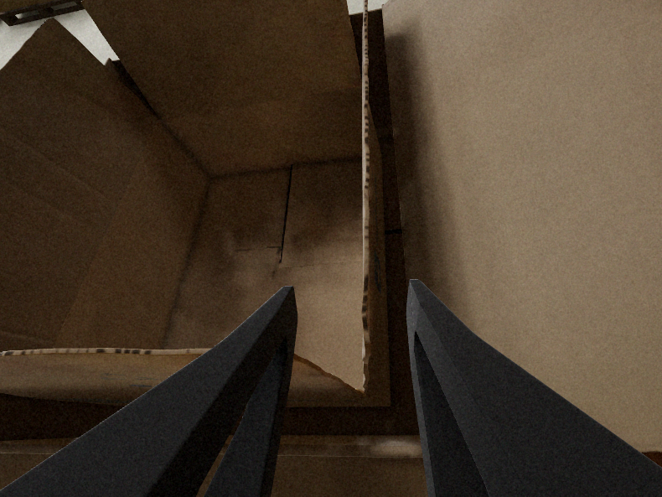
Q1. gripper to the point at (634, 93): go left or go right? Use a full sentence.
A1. Relative to the end effector, the point at (634, 93) falls on the right.

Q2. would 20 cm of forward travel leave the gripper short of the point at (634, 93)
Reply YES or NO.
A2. NO

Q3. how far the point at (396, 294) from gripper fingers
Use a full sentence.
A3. The Euclidean distance from the gripper fingertips to the point at (396, 294) is 43.1 cm.

